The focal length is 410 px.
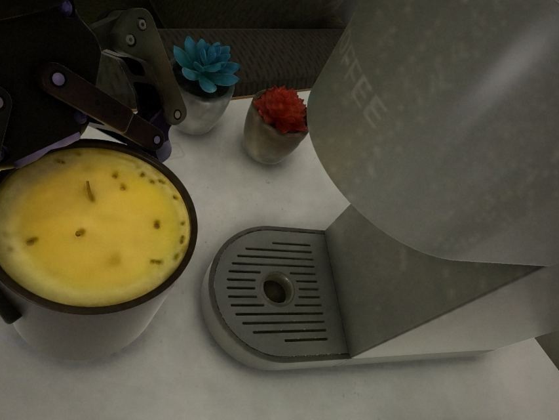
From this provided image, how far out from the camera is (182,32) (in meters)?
0.549

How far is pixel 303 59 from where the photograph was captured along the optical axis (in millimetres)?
621

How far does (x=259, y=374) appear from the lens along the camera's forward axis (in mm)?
297

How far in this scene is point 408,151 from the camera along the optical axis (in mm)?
120

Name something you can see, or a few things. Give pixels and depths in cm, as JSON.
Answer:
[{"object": "red succulent", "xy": [276, 119], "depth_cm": 36.7}, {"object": "candle", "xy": [130, 215], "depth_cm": 19.8}]

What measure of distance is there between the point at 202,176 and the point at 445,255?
265mm

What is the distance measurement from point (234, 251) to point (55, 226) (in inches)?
5.74

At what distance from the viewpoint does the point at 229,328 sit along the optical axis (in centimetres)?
27.5

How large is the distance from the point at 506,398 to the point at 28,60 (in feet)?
1.427

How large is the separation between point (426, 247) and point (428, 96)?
0.188 ft

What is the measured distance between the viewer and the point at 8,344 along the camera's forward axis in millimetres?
251

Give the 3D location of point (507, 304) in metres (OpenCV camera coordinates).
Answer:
(0.124, 0.051, 0.217)

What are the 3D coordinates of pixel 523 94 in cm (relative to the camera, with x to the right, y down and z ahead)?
(5.8, -2.7, 9.4)

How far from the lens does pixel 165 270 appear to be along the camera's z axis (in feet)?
0.625

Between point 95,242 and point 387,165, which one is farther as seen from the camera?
point 95,242

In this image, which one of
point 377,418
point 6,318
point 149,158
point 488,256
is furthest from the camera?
point 377,418

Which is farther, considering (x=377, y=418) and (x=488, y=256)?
(x=377, y=418)

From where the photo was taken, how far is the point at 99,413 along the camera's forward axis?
0.817 ft
